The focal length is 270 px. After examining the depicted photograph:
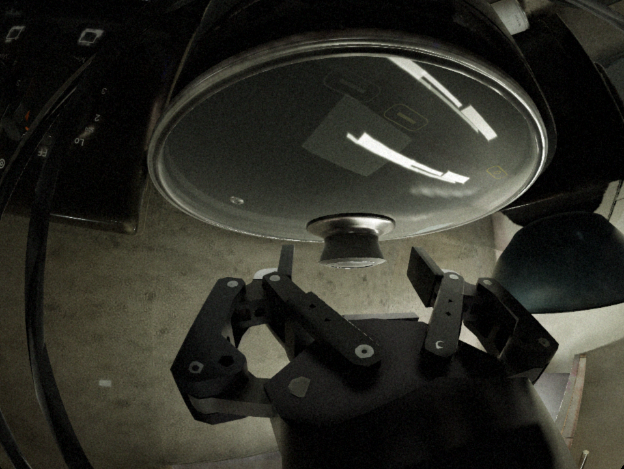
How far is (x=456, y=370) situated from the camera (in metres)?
0.07

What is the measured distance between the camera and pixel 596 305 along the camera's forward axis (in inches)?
6.48

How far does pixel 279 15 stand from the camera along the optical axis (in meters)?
0.06

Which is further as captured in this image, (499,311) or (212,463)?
(212,463)

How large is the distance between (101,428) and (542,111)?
1.375 ft

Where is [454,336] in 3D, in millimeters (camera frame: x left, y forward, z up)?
(-47, 76, -34)

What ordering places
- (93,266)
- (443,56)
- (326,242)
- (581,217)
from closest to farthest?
(443,56), (326,242), (93,266), (581,217)

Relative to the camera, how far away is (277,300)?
10.4 centimetres

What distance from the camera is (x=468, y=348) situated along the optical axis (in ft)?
0.26

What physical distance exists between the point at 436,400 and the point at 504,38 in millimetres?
106

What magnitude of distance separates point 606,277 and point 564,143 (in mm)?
159

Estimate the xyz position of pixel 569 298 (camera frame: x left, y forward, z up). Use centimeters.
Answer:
(-28.1, 19.2, -7.1)

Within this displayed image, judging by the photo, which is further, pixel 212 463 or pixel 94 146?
pixel 212 463

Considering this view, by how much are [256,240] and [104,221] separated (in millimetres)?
181

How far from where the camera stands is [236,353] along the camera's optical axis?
0.247 feet

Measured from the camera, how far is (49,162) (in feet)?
0.11

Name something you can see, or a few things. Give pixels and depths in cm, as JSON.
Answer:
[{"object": "large bowl", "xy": [571, 267], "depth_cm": 20.2}]

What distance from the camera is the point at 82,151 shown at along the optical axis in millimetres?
114
